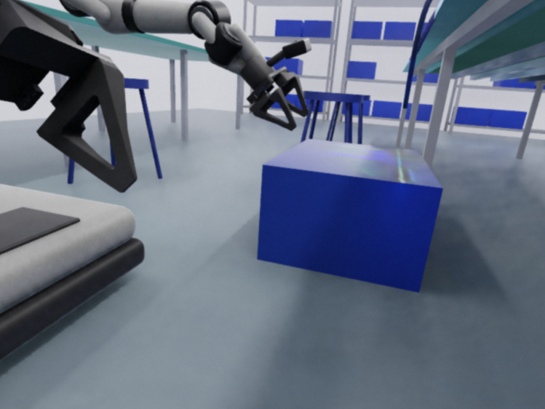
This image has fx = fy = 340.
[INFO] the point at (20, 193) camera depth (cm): 81.5
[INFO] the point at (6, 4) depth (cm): 16.7
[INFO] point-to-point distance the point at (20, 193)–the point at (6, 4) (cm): 80.1
